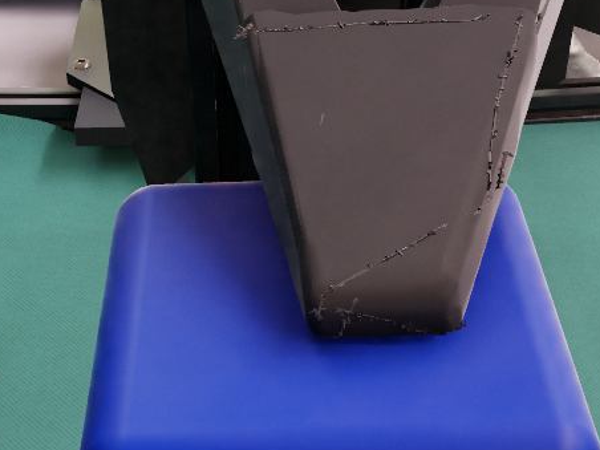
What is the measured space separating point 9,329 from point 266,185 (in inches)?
14.37

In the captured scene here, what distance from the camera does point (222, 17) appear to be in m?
0.121

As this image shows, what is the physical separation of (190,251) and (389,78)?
0.023 metres

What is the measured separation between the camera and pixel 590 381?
42.8 centimetres

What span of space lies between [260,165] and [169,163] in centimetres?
10.5

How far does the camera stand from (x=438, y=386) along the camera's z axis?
0.296 ft

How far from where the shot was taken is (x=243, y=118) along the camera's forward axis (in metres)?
0.116

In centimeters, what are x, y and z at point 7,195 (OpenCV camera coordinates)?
(-12.9, -1.3, 53.0)

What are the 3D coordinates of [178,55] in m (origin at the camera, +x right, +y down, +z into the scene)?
(-0.020, -0.028, 0.199)

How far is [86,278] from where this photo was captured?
1.574 ft

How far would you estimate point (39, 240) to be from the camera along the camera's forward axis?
1.645ft

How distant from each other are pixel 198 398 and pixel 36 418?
13.26 inches

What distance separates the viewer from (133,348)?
0.095 meters

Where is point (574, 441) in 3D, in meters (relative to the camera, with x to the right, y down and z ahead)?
(0.020, 0.016, 0.086)

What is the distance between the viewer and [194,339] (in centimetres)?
9.5

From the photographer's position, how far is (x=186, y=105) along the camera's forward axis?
20.4 cm

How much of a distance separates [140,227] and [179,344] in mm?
18
